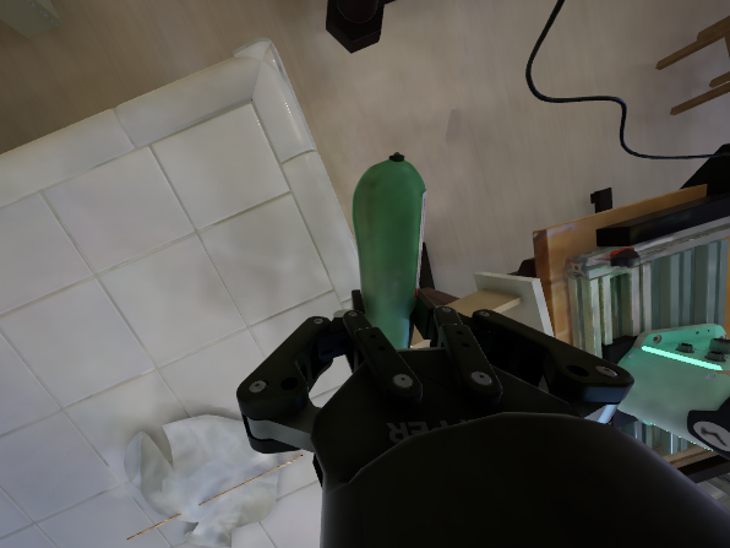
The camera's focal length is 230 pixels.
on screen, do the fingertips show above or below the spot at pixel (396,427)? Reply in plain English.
In the picture, the fingertips are above the spot at pixel (396,427).

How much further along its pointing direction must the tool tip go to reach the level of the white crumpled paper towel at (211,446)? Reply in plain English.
Approx. 0.7 inches.

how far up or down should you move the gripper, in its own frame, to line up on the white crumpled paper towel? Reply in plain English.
7.3 inches down relative to the gripper axis.

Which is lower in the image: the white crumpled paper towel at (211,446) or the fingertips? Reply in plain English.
The white crumpled paper towel at (211,446) is lower in the image.

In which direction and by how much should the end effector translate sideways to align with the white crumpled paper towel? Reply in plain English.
Probably 7.0 inches to the left.

